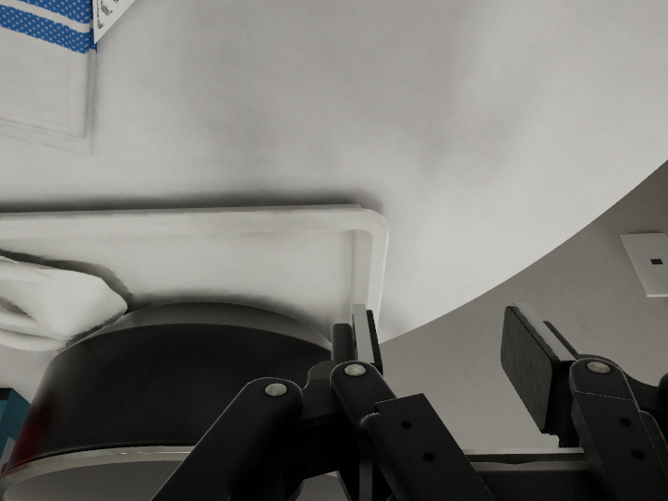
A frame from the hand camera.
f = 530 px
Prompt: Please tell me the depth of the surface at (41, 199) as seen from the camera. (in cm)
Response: Roughly 28.2 cm from the viewpoint.

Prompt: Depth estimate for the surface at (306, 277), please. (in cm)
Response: 34.1 cm from the camera.

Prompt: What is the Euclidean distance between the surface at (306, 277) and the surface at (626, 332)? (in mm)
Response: Roughly 599 mm in a straight line.

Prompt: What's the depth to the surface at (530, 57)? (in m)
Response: It's about 0.224 m away.

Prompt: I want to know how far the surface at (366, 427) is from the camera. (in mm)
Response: Roughly 100 mm from the viewpoint.

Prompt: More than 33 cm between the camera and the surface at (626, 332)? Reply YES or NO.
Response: YES

